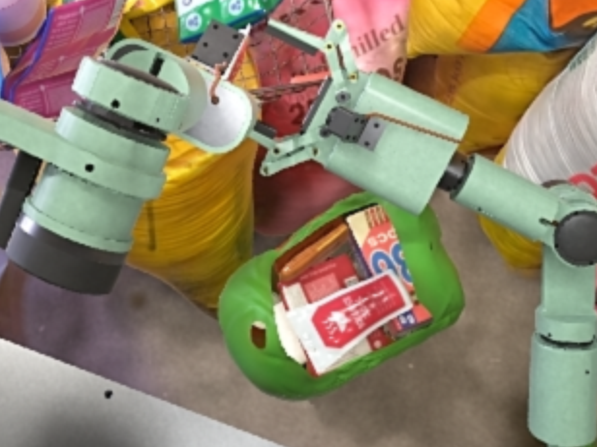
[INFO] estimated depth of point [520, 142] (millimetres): 1362
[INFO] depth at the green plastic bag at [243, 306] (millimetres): 1271
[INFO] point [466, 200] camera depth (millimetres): 885
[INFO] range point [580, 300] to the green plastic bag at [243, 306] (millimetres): 456
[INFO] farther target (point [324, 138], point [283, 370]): point [283, 370]
